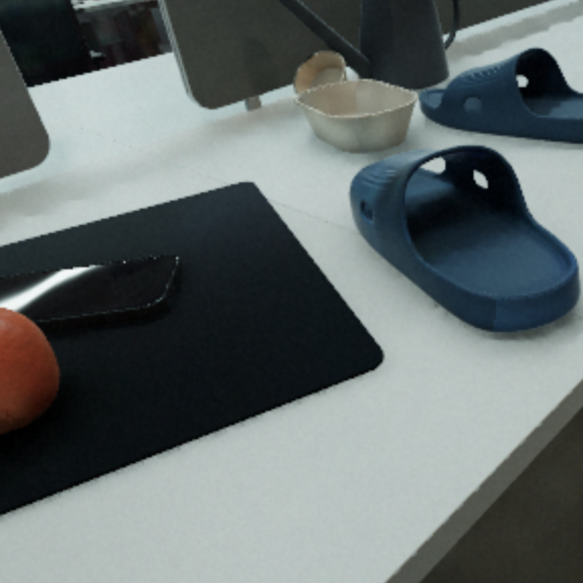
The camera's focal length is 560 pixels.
Prompt: Taking 54 centimetres as the threshold, is the dark watering can seen at (401, 53) beyond it from the camera?
Response: yes

Prompt: what depth is the smartphone seen at (63, 288) at
Response: 48 centimetres or so.

Prompt: Does the beige open tub seen at (347, 120) appear deeper in the image than pixel (53, 191)?
Response: no

Prompt: Report the depth value at the slipper seen at (551, 98).
Response: 65 centimetres from the camera.

Prompt: distance from camera to pixel (555, 555)?
Response: 92 centimetres, roughly.

Prompt: How far away does pixel (292, 134) sit from the point where this was shot?
Response: Roughly 77 centimetres from the viewpoint.

Prompt: Depth estimate for pixel (501, 132), please.
Response: Approximately 62 centimetres.

